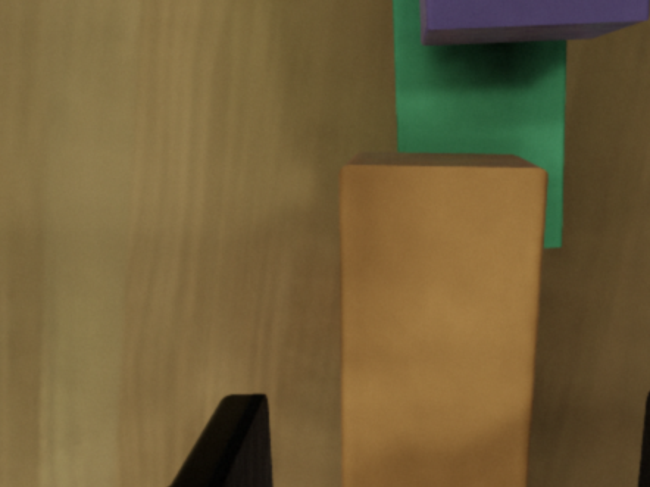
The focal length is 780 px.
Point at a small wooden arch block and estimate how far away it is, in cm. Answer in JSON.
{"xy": [408, 300], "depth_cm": 14.2}
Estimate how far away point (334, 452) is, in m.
0.272
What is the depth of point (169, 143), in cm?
24.3
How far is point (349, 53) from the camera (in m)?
0.235
